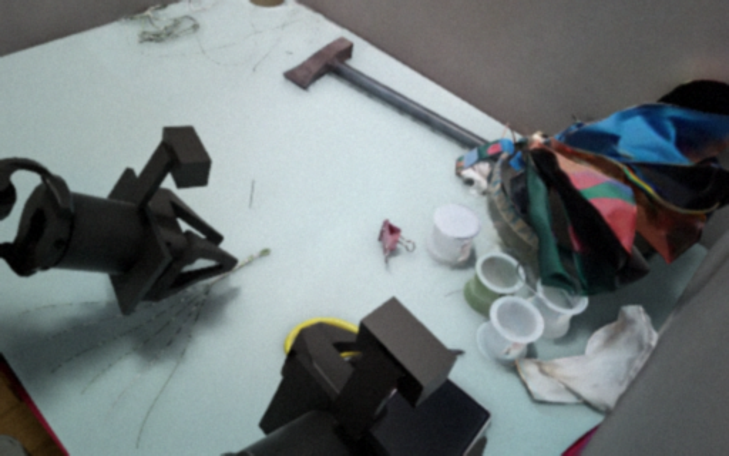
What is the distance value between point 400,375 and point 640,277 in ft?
1.105

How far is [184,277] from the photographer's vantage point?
0.476m

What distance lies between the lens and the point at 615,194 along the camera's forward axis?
48.2 centimetres

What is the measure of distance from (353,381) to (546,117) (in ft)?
1.792

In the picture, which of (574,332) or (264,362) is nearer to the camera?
(264,362)

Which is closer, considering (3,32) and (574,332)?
(574,332)

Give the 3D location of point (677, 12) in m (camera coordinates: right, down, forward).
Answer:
(0.309, -0.213, 0.550)

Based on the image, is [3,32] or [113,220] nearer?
[113,220]

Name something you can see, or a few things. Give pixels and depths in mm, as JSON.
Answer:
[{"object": "hammer", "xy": [316, 64], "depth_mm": 755}, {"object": "pink binder clip", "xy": [389, 238], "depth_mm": 562}, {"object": "white thread spool", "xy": [443, 242], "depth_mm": 567}, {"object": "empty white spool", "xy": [523, 325], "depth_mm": 524}, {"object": "crumpled white cloth", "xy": [578, 378], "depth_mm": 503}, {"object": "crumpled multicolour fabric", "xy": [665, 140], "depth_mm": 519}]

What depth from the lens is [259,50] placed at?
795 millimetres

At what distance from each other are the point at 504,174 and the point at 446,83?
0.203 metres

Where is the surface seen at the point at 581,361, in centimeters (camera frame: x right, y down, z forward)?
(20.2, 12.4, 51.7)

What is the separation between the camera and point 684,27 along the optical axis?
0.553 m

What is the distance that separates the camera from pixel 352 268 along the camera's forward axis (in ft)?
1.857

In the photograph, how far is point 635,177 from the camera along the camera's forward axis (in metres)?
0.493

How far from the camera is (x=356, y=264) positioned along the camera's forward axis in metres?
0.570

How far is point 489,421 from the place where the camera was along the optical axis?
470 mm

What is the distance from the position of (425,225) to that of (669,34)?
315 mm
